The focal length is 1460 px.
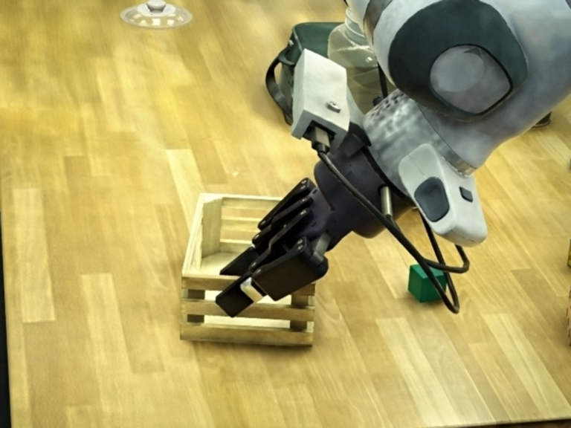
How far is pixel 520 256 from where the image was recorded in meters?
1.374

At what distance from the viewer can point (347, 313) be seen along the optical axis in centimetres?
126.5

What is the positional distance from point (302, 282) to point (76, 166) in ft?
1.539

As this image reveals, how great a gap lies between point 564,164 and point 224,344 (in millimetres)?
528

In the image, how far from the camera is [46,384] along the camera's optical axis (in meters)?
1.144

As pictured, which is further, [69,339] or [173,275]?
[173,275]

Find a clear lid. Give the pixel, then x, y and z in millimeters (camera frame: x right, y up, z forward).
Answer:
(169, 20), at (-150, 252, 1898)

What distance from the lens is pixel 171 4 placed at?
199.5 cm

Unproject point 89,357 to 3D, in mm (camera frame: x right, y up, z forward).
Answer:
(-159, -116, 1182)

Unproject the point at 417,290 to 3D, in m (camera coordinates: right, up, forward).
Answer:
(0.116, -0.068, 1.286)

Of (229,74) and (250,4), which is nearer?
(229,74)

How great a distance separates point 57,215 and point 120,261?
0.112 metres

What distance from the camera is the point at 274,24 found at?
1.937 meters

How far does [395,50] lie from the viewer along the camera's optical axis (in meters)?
1.002

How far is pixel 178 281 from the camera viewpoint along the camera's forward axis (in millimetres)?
1302

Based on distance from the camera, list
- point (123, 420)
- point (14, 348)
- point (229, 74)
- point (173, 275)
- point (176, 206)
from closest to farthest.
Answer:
point (123, 420) → point (14, 348) → point (173, 275) → point (176, 206) → point (229, 74)

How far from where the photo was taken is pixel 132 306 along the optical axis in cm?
125.8

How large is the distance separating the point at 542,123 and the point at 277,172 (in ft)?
1.107
